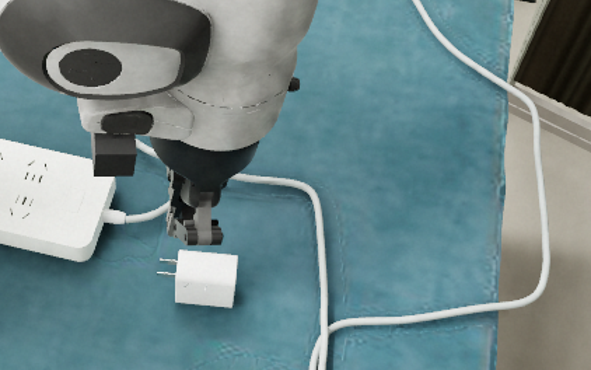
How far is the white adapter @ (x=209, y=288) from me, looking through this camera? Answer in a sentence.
The photo places the white adapter @ (x=209, y=288) at a depth of 86.8 cm.
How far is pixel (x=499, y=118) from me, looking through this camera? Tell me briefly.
The photo places pixel (x=499, y=118) at a depth of 105.1 cm.
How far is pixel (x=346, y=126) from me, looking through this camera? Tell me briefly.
The photo places pixel (x=346, y=126) at a depth of 102.4 cm.
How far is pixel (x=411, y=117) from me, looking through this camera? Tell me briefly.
The photo places pixel (x=411, y=117) at a depth of 104.0 cm.
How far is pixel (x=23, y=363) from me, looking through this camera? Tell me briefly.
The photo places pixel (x=23, y=363) at a depth of 85.2 cm.
